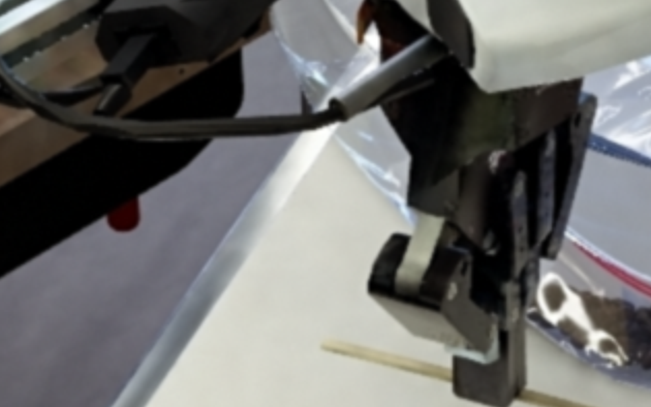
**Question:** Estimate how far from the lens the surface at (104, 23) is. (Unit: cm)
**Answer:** About 103 centimetres

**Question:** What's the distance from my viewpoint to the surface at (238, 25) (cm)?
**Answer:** About 102 centimetres

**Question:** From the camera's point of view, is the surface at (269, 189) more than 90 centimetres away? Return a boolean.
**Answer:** True

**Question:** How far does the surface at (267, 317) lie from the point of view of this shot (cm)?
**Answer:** About 129 centimetres

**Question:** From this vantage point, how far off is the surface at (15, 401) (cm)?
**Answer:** About 260 centimetres

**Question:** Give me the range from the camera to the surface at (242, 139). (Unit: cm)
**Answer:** About 289 centimetres

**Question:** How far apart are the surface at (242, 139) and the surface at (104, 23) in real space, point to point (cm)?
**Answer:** About 187 centimetres

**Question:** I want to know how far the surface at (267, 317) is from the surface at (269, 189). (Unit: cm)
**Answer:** About 17 centimetres

